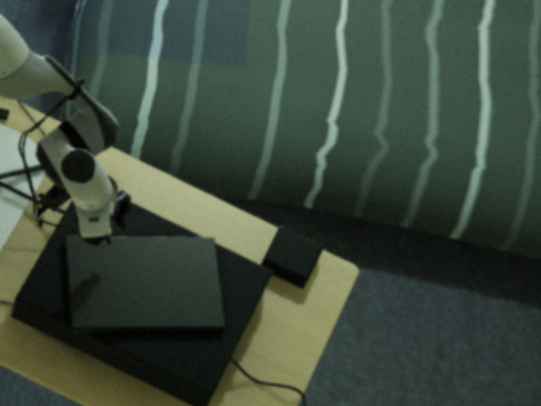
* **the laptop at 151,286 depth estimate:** 4.4 m.
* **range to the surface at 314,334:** 4.5 m.
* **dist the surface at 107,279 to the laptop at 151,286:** 0.1 m.
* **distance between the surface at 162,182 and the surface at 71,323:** 0.5 m.
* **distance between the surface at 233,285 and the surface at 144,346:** 0.3 m.
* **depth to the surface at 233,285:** 4.5 m.
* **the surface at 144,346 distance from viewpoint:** 4.3 m.
